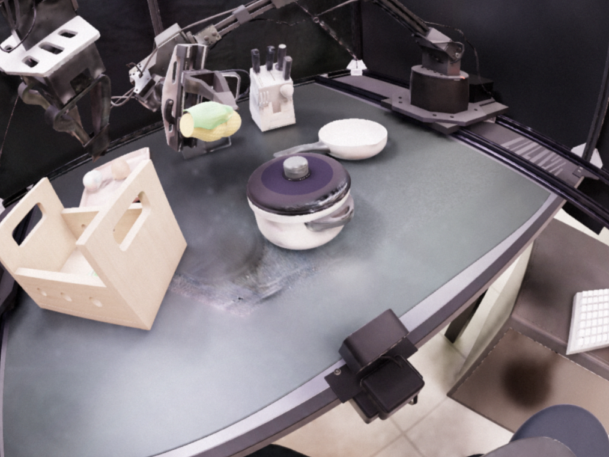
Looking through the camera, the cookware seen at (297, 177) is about 33.3 cm away.
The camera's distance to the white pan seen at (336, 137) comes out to 55.6 cm.
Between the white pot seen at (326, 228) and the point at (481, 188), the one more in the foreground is the white pot seen at (326, 228).
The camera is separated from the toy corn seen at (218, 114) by 28.9 cm.
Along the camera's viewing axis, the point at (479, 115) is 53.9 cm out.
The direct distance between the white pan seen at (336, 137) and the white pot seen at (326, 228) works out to 29.5 cm.
